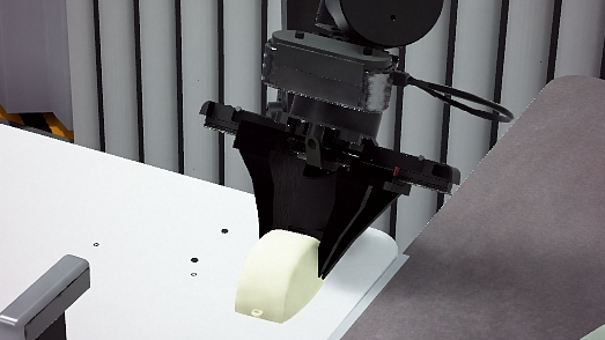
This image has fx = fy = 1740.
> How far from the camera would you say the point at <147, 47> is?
~2.71 m
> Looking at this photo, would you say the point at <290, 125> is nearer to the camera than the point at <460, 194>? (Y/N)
Y
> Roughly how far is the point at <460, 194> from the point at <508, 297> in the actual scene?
~0.16 m
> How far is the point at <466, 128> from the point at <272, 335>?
~1.21 m
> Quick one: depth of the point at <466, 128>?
~2.50 m
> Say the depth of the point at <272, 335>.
~1.33 m
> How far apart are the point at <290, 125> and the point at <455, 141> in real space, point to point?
~1.44 m
